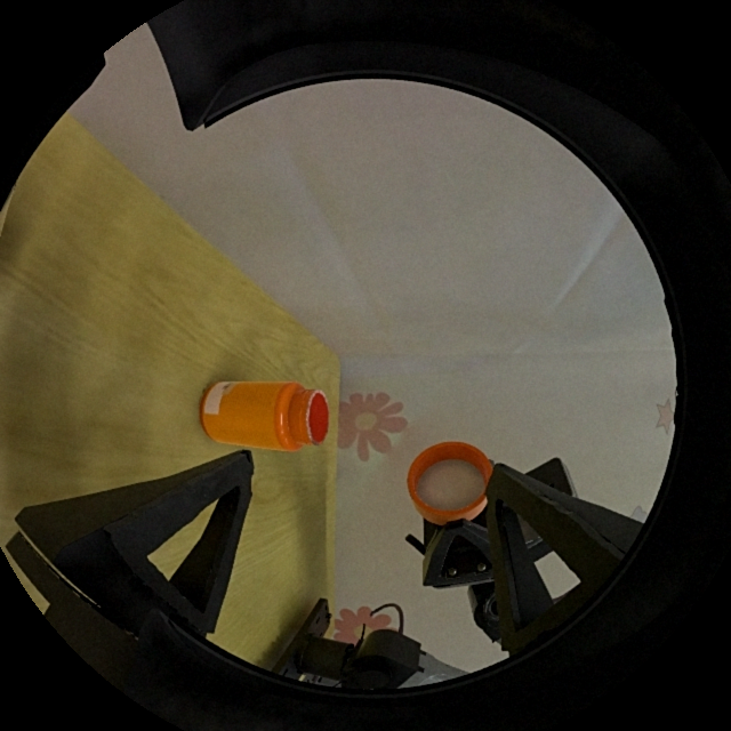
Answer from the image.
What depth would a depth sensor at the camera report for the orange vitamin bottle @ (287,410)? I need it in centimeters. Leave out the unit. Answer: 18.0
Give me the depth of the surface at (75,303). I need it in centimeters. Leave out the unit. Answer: 9.3
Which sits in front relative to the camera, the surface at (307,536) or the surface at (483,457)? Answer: surface at (483,457)
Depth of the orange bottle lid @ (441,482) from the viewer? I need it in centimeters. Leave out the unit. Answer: 16.0
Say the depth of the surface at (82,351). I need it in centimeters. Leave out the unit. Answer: 10.0
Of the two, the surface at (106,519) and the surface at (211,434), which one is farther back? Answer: surface at (211,434)
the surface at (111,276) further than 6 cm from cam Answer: yes
